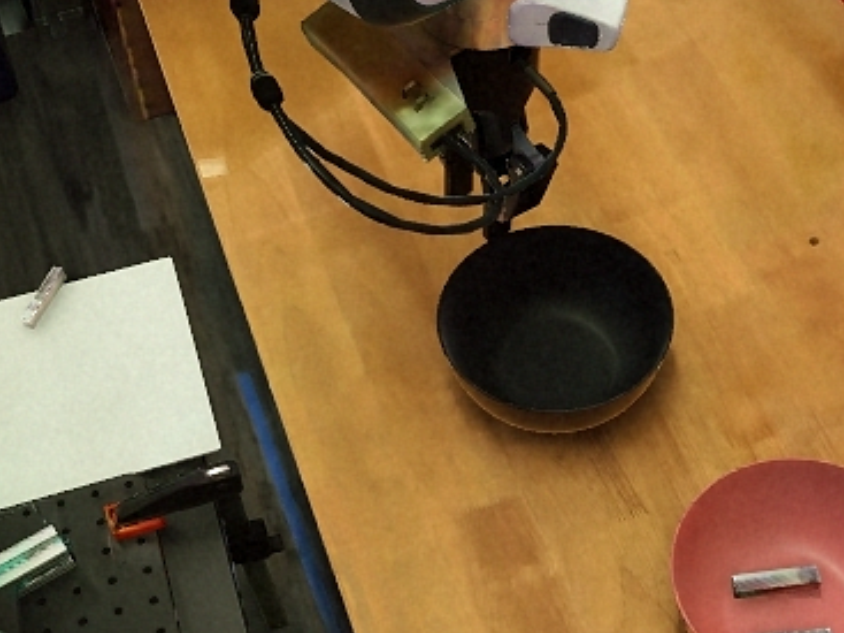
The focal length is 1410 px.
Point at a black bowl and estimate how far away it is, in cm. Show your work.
Location: (541, 369)
Endpoints: (436, 329), (673, 329)
Apparent size = 673 − 436 = 237 px
True size ≈ 17.2 cm
Distance from the camera = focal length × true size / apparent size = 1410 × 17.2 / 237 = 102.3 cm
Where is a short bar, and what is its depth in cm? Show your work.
Location: (801, 581)
Endpoints: (731, 587), (820, 576)
Apparent size = √((820 − 731)² + (587 − 576)²) = 90 px
True size ≈ 6.1 cm
Distance from the camera = focal length × true size / apparent size = 1410 × 6.1 / 90 = 95.6 cm
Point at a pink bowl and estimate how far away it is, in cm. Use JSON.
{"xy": [780, 516], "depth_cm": 97.0}
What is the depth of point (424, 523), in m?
0.996
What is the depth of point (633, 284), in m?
1.057
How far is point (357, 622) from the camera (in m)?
0.956
